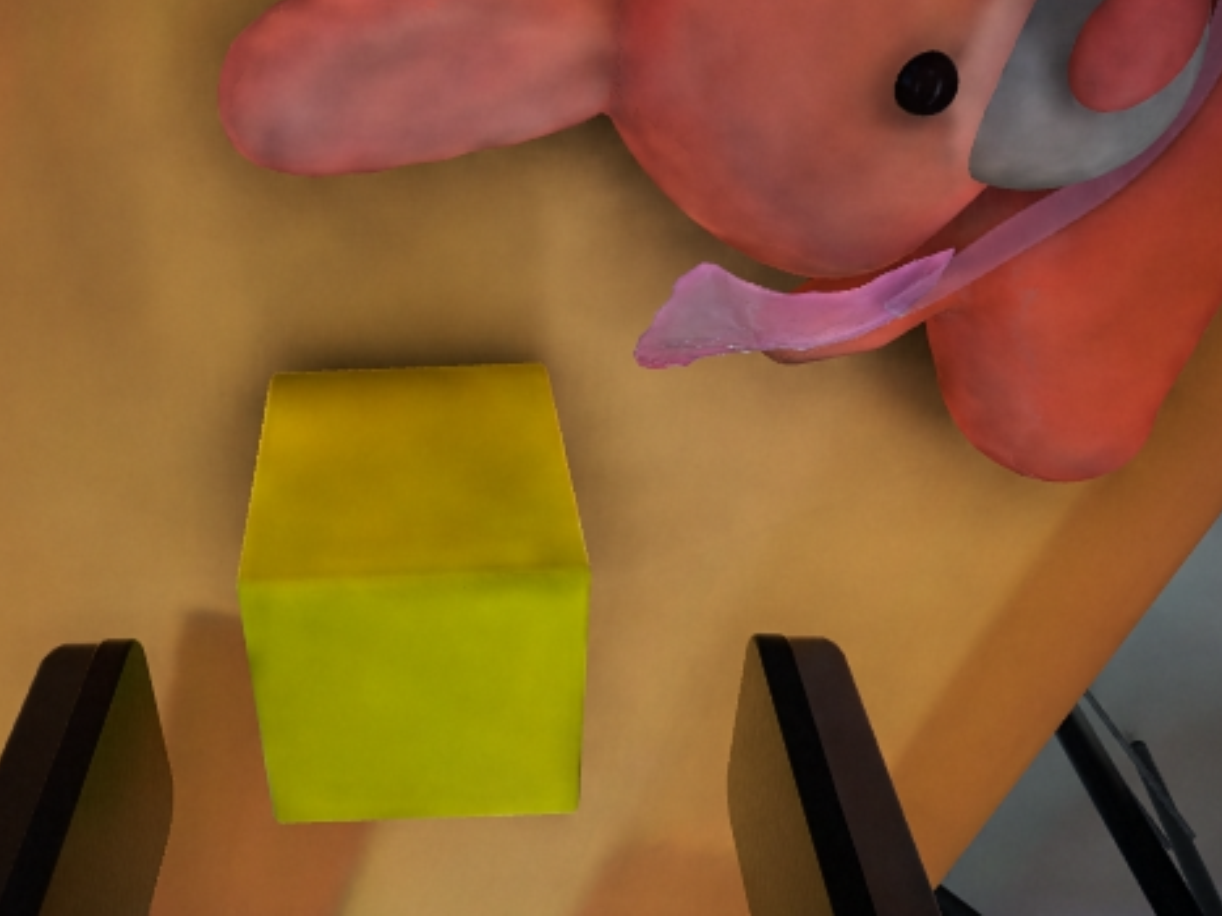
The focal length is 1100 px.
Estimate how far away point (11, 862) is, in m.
0.07
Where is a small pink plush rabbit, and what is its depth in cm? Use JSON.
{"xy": [1027, 116], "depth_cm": 6.5}
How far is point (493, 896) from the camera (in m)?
0.15
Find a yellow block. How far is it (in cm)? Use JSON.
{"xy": [446, 503], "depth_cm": 9.0}
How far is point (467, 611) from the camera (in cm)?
8.4
